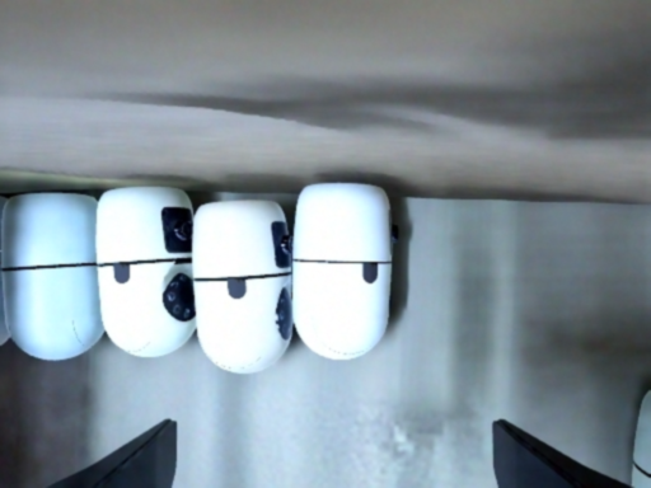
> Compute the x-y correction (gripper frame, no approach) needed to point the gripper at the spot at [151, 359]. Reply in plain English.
To line the gripper up with the spot at [151, 359] in its own frame, it should move 143 millimetres to the left and 33 millimetres down.
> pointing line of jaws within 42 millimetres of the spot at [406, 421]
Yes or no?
No
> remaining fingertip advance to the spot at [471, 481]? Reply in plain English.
Estimated 252 millimetres.
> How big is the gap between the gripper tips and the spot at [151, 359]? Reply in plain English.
The fingertips are 313 millimetres from the spot at [151, 359].
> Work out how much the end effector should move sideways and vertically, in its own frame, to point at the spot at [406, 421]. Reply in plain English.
The alignment correction needed for the spot at [406, 421] in the end effector's frame is 60 millimetres to the right and 76 millimetres down.
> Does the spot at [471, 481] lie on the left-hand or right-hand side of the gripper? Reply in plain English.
From what I can see, right.
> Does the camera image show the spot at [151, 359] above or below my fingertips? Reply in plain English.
The spot at [151, 359] appears above the fingertips in the camera image.
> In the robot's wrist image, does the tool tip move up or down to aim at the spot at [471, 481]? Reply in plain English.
Go down.
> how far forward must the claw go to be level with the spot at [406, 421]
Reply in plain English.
Approx. 257 millimetres.
